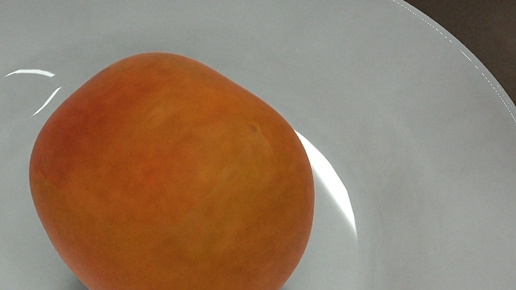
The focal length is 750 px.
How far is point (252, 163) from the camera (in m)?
0.168
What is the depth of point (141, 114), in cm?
17.1
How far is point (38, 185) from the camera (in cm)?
17.8
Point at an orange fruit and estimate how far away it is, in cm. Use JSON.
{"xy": [212, 224], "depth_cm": 16.2}
